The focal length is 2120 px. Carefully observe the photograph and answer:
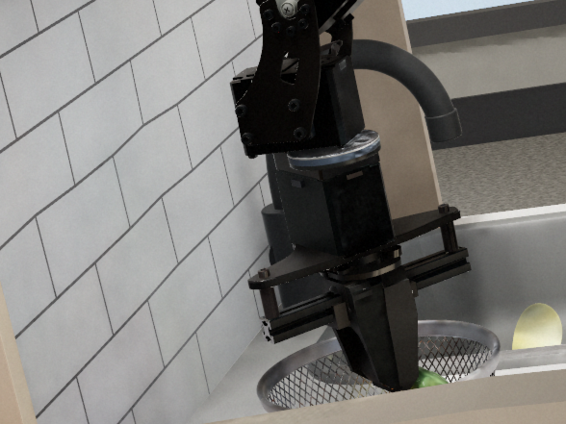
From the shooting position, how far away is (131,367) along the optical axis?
102.3 cm

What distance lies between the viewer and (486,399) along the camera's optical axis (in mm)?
632

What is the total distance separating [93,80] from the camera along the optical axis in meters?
1.023

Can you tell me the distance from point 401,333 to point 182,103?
0.918ft

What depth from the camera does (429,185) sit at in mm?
1317

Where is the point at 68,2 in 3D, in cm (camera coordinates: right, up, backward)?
(-10.2, 9.9, -100.7)

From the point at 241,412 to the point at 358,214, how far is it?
0.226 metres

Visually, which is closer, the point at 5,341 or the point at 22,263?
the point at 5,341

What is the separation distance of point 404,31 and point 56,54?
358 mm

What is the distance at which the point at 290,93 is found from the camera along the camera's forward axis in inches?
33.96

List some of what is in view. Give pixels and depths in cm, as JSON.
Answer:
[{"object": "silver mesh basket", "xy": [289, 365], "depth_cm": 96.4}]

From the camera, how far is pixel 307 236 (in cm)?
90.4

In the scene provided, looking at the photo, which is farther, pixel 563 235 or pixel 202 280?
pixel 563 235

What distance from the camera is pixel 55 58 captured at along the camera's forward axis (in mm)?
984

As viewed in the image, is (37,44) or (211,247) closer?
(37,44)

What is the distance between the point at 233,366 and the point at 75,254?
0.648 ft

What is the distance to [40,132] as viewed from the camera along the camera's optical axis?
0.959 m

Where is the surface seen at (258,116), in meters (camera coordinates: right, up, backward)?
(-0.010, 0.039, -0.871)
